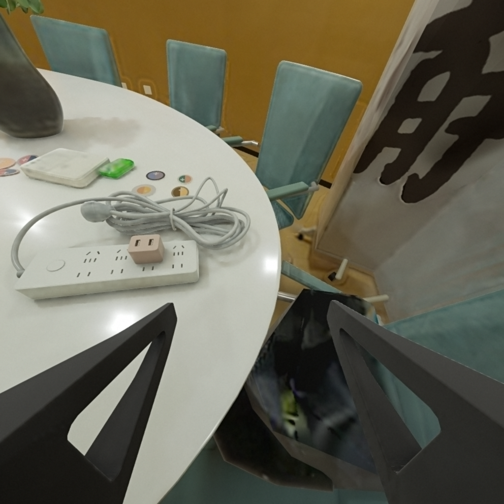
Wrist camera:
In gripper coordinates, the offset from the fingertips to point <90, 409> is 0.17 metres to the left, 0.16 metres down and 0.02 metres forward.
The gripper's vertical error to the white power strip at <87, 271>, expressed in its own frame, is 0.06 metres down.
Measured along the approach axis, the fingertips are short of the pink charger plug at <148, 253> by 0.15 metres.
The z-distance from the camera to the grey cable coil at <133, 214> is 0.31 metres.
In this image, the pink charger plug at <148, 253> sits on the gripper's left.
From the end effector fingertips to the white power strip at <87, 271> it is 0.28 metres.
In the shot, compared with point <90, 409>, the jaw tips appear higher.
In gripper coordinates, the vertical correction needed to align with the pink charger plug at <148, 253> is 0.04 metres down.
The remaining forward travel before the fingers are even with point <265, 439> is 0.06 metres.
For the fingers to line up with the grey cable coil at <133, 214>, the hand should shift 0.20 metres to the left.
